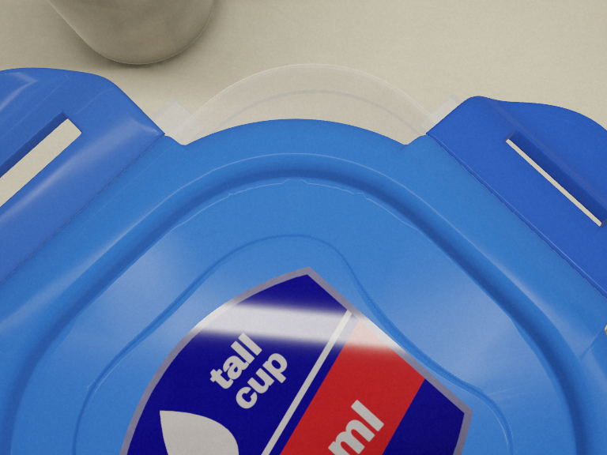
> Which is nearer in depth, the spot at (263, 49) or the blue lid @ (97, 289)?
Of the spot at (263, 49) and the blue lid @ (97, 289), the lower depth value goes to the blue lid @ (97, 289).
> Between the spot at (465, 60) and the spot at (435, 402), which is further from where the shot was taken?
Looking at the spot at (435, 402) and the spot at (465, 60), the one further back is the spot at (465, 60).
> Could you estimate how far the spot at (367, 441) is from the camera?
The depth of the spot at (367, 441) is 97 mm.
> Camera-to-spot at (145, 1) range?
In this image, the depth of the spot at (145, 1) is roughly 275 mm.
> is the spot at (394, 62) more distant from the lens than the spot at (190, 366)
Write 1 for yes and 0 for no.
1
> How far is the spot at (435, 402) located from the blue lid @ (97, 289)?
Measured point to point, the spot at (435, 402) and the blue lid @ (97, 289) are 46 mm apart.
